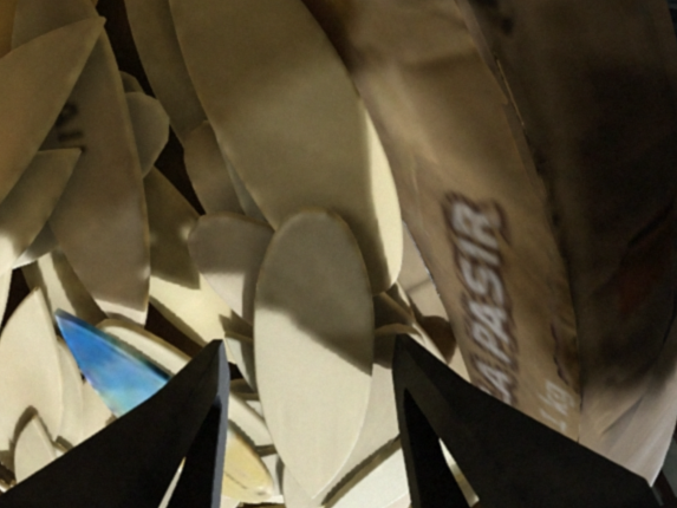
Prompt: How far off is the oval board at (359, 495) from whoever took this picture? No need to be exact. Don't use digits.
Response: Fifteen centimetres

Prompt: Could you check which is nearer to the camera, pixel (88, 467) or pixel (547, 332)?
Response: Pixel (88, 467)

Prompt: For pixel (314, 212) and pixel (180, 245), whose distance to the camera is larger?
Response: Pixel (180, 245)

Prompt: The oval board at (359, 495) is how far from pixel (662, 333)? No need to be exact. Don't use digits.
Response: Twelve centimetres

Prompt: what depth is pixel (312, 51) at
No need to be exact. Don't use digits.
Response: Nine centimetres

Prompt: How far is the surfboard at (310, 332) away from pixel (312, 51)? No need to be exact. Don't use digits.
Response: Seven centimetres

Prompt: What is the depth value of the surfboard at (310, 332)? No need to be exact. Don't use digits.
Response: Eleven centimetres

